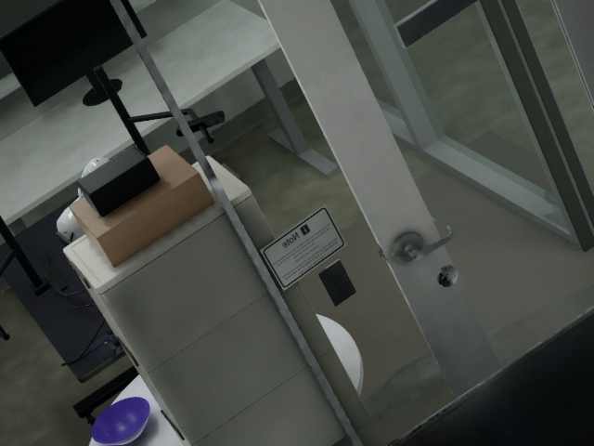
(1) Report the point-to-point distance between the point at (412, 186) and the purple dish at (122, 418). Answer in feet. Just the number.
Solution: 3.9
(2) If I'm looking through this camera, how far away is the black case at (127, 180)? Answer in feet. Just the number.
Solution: 13.0
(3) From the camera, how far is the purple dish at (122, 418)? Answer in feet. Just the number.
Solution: 16.0
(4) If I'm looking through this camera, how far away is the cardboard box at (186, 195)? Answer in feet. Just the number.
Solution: 13.0
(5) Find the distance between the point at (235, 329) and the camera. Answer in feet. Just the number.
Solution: 13.5
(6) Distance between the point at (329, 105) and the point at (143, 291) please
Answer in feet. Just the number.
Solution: 2.5
